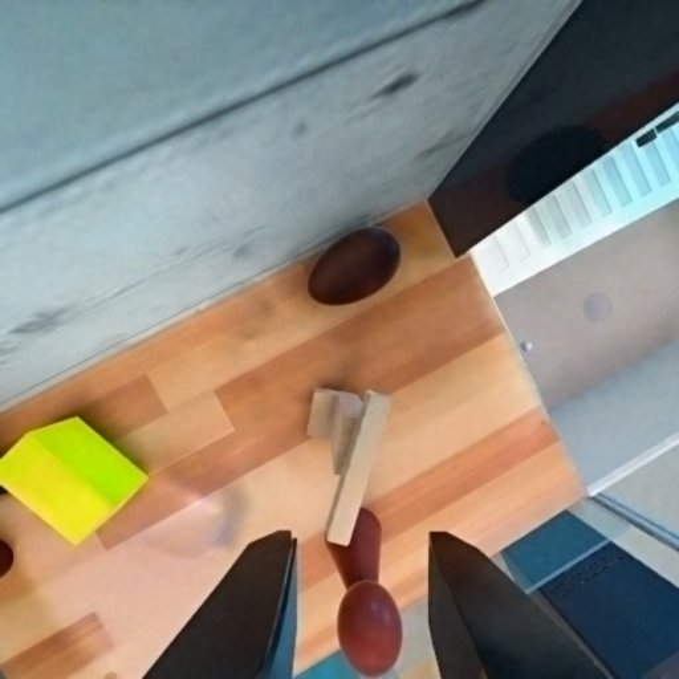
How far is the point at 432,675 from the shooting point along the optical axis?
56.8 cm

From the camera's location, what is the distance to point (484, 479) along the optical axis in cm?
18.6

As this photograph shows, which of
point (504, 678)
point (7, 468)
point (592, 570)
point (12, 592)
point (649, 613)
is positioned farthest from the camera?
point (592, 570)

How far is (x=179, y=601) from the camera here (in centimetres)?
17.1

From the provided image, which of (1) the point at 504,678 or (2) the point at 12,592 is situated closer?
(1) the point at 504,678

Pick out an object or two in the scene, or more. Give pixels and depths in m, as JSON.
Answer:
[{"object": "wooden stick", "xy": [353, 488], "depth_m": 0.111}, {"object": "yellow rectangular block", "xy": [77, 472], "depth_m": 0.138}, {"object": "wooden block", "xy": [325, 409], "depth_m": 0.162}, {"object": "dark red toy", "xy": [374, 627], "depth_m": 0.112}, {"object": "dark red egg", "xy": [341, 269], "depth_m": 0.139}]

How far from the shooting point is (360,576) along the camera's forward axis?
0.14 meters

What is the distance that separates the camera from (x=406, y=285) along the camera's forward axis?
0.18 m

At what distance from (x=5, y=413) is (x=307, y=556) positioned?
0.695ft

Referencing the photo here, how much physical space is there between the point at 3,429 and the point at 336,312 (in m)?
0.22

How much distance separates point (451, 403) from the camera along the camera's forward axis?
184mm

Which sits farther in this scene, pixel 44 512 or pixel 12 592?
pixel 12 592

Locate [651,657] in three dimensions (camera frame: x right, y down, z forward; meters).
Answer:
(0.397, 0.403, 0.330)

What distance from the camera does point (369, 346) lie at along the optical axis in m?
0.18

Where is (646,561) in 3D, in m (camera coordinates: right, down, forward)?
(0.942, 0.681, 0.797)

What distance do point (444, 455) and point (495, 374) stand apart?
68 millimetres

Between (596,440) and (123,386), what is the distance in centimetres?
37.3

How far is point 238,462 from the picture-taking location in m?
0.17
